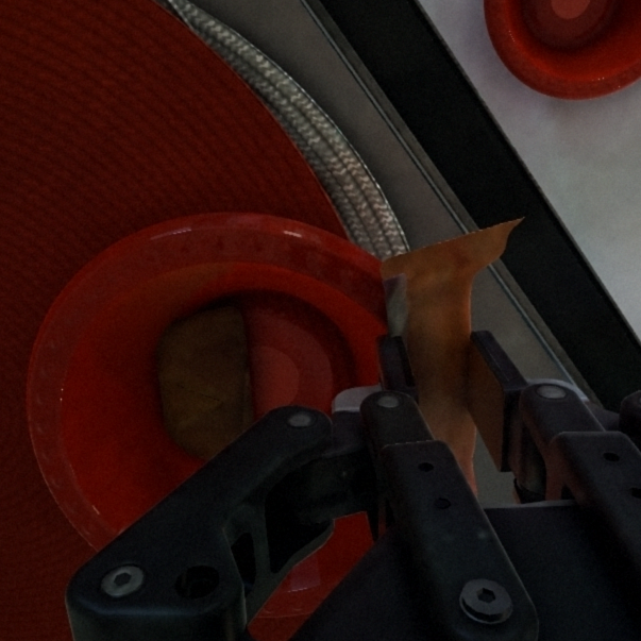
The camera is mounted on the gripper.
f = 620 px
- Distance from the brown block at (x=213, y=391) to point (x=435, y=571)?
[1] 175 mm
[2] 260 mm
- [1]
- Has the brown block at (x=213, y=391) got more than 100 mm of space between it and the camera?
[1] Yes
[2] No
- [1]
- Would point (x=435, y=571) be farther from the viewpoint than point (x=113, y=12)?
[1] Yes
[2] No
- [2]
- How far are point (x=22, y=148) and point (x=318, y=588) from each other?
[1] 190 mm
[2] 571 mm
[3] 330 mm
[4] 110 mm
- [1]
